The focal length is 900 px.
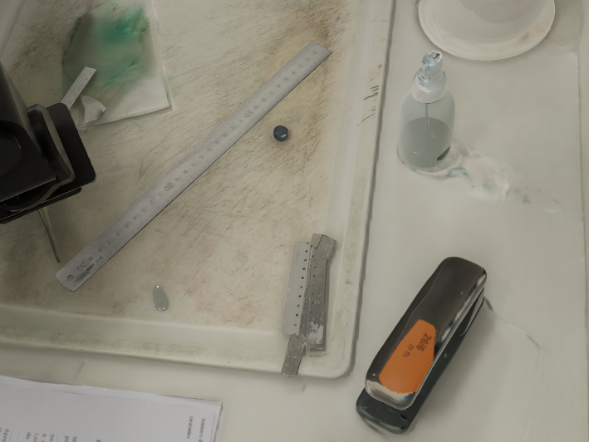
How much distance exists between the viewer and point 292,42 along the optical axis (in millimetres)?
836

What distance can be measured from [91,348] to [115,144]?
0.199m

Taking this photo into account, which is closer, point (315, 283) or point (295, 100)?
point (315, 283)

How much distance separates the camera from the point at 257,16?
33.86 inches

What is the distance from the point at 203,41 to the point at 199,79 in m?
0.048

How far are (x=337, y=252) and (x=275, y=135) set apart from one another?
0.411 feet

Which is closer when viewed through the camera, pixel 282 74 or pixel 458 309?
pixel 458 309

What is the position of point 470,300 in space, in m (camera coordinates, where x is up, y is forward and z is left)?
(-0.055, 0.630, -0.121)

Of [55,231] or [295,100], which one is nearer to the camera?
[55,231]

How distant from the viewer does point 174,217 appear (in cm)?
74.1

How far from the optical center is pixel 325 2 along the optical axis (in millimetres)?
861

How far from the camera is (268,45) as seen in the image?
0.838 metres

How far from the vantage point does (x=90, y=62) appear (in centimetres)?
84.6

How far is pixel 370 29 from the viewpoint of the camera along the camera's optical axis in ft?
2.748

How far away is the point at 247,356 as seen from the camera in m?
0.666

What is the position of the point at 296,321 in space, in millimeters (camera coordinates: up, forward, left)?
(-75, 675, -1)
